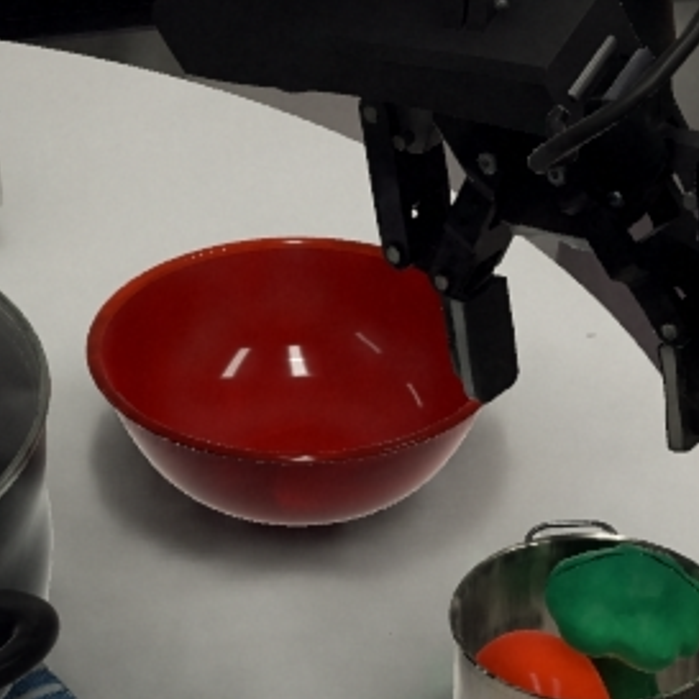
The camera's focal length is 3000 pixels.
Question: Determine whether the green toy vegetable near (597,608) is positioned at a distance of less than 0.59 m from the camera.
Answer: No.

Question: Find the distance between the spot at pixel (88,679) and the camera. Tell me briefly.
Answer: I'd say 1.048 m.

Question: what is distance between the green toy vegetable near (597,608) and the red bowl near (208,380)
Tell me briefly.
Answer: Estimated: 0.270 m.

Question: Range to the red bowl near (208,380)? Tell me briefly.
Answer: Roughly 1.188 m from the viewpoint.

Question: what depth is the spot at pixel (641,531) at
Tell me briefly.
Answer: Maybe 1.125 m.

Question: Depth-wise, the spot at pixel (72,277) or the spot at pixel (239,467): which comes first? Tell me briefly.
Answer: Going with the spot at pixel (239,467).

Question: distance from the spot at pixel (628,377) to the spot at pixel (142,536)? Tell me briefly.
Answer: The distance is about 0.222 m.

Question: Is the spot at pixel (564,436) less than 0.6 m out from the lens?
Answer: No.

